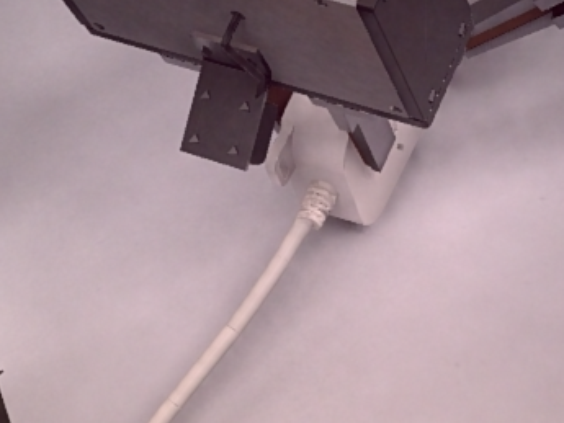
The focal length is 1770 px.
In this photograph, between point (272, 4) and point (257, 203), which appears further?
point (257, 203)

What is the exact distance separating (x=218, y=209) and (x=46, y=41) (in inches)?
5.41

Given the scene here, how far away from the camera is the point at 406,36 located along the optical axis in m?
0.563

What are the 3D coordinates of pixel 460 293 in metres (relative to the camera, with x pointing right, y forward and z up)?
(0.072, 0.718, -0.033)

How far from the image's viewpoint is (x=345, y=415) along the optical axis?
0.701 m

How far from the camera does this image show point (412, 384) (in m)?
0.701

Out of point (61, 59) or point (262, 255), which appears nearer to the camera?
point (262, 255)

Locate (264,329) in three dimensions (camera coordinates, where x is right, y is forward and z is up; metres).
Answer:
(-0.007, 0.730, -0.049)

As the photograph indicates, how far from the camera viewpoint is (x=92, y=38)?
0.834 metres

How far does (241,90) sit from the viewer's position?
620mm

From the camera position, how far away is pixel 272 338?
727mm

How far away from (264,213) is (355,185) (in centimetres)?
6.4

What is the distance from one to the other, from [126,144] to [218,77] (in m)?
0.179

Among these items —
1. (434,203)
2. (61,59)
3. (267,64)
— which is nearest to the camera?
(267,64)

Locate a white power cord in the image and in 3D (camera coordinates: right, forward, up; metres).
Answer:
(255, 298), at (-0.010, 0.700, -0.034)

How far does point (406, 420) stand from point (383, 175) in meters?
0.105

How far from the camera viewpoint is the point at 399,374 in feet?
2.312

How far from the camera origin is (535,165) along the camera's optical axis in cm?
74.1
